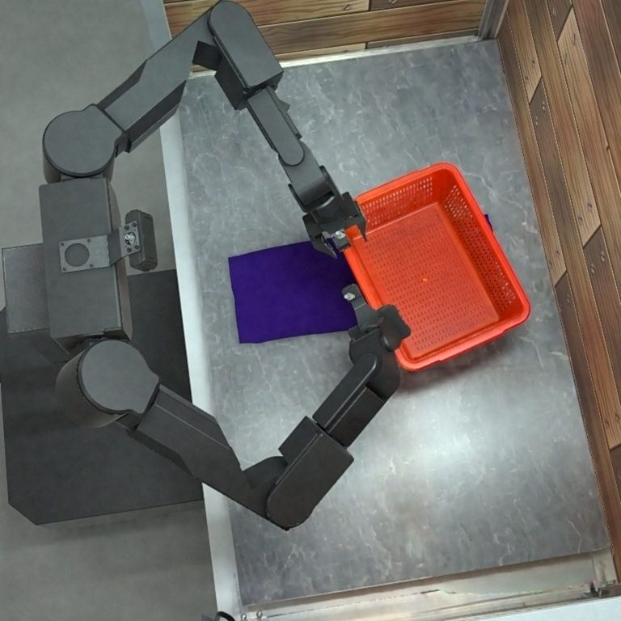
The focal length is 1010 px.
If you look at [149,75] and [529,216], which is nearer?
[149,75]

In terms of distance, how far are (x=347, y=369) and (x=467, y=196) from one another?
42.5 cm

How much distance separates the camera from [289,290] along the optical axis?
2.101 m

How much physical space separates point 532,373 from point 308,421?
57.0 cm

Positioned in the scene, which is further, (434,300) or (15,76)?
(15,76)

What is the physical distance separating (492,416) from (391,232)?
424mm

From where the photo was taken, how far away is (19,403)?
2.552 metres

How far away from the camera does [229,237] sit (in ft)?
7.019

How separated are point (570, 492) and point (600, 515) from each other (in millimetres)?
72

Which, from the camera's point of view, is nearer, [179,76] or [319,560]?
[179,76]

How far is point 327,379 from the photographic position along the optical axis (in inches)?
80.94

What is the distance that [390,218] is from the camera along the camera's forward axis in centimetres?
206.2

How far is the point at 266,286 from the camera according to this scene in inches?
82.86

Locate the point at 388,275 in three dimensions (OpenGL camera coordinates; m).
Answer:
(0.157, 0.071, -2.035)

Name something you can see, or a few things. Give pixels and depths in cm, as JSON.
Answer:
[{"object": "orange plastic basket", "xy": [401, 262], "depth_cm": 204.3}]

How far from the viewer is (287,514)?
66.14 inches

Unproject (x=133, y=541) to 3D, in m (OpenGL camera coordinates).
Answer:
(-0.473, -0.618, -2.706)

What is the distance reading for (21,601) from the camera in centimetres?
266.2
